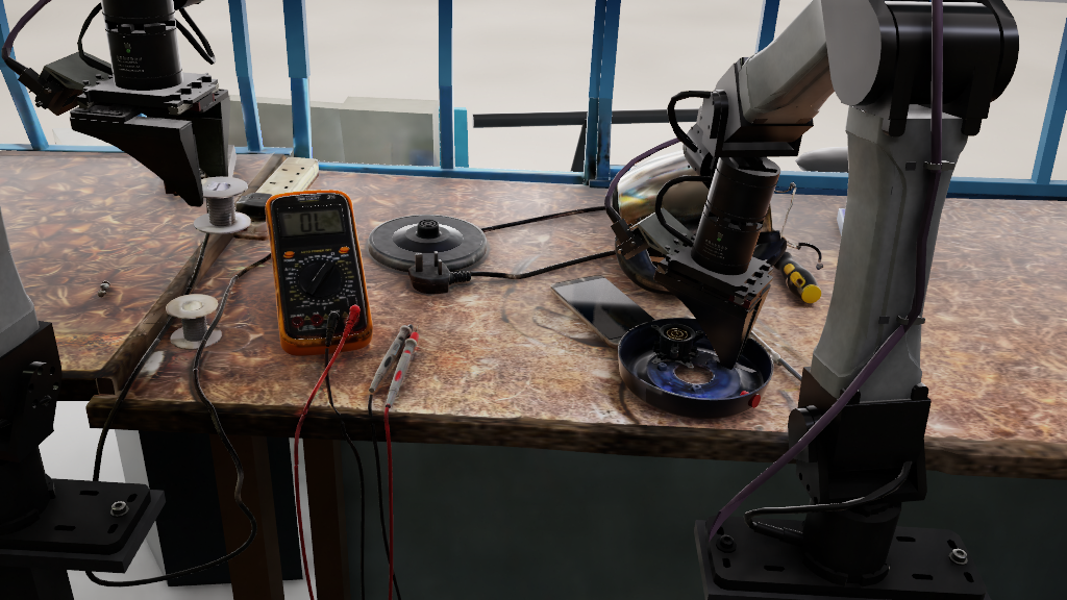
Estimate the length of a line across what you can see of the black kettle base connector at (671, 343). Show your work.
Actual size ~ 4.3 cm
Edge pixels: (654, 341), (696, 347)
Size in the image = sqrt((696 - 654)**2 + (347 - 341)**2) = 42 px
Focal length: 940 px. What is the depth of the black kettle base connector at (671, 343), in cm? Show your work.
Depth = focal length * actual size / size in the image = 940 * 4.3 / 42 = 96.2 cm
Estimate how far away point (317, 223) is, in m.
0.998
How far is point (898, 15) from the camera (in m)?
0.558
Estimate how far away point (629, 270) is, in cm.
109.5
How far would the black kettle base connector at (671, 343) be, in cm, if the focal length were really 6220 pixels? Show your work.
Depth = focal length * actual size / size in the image = 6220 * 4.3 / 42 = 636.8 cm
